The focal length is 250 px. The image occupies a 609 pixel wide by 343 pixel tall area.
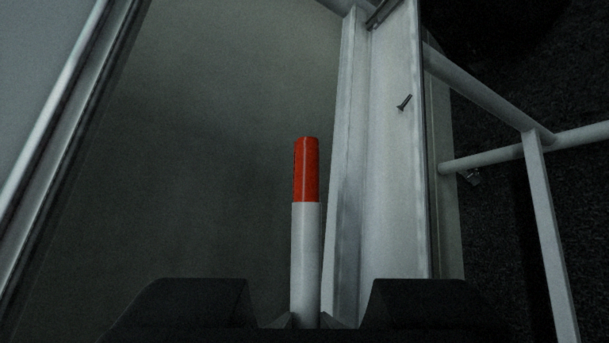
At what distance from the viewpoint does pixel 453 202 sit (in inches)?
31.91

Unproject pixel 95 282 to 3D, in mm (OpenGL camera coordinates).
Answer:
(-304, -161, -358)

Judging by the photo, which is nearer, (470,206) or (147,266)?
(147,266)

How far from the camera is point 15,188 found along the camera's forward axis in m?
0.118

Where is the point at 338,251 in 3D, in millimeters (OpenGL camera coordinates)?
(30, -70, -215)

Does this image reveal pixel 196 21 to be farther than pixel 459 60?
No

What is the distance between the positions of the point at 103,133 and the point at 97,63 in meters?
0.328

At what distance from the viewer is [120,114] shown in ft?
1.376

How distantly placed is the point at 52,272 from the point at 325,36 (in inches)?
29.77

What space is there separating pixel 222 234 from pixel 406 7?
433 millimetres

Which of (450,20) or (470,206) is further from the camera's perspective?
(470,206)

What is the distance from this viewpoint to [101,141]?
15.70 inches

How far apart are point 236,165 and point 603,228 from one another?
0.798 meters

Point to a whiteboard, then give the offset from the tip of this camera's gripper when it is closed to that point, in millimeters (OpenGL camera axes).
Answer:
(387, 125), offset (79, 129, -91)

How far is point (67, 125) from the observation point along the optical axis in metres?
0.134

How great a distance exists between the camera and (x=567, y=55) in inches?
26.08

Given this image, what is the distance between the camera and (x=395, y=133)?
0.223 meters

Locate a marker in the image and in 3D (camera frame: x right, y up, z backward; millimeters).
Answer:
(307, 262), at (2, -53, -145)

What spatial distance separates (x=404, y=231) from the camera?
0.189 meters
